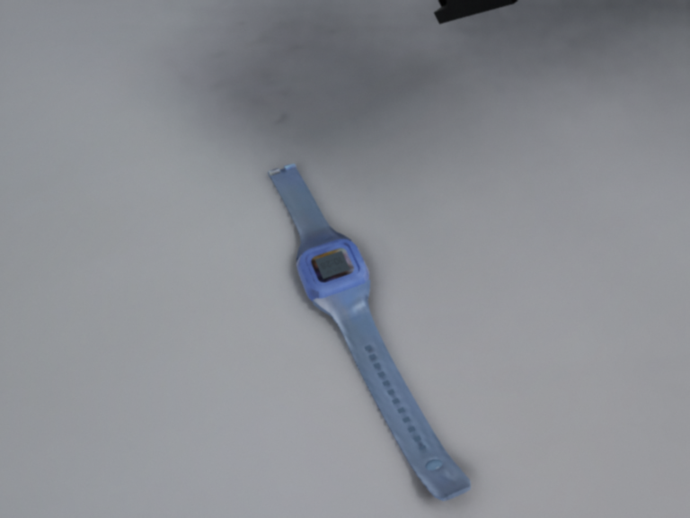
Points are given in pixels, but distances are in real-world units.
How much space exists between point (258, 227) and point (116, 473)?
0.488 feet

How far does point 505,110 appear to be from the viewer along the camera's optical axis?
1.403ft

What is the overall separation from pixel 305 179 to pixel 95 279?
5.20 inches

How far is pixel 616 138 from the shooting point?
410mm

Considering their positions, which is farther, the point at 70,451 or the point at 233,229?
the point at 233,229

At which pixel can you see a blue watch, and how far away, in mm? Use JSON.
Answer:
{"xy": [332, 263], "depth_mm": 338}

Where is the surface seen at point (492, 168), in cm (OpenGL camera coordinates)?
(9.0, 5.5, -39.5)

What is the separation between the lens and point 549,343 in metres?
0.321

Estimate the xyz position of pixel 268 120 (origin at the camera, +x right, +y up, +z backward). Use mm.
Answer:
(-50, 90, -425)

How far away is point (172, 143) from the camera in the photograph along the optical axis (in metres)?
0.413

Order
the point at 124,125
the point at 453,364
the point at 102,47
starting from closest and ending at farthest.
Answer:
the point at 453,364, the point at 124,125, the point at 102,47

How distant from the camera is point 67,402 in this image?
1.002 feet

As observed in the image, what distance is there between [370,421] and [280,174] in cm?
16.4

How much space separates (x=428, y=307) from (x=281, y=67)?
0.723 ft

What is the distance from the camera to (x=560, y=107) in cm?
42.9

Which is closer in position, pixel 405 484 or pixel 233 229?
pixel 405 484

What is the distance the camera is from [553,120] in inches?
16.58

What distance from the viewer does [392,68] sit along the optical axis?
17.97 inches
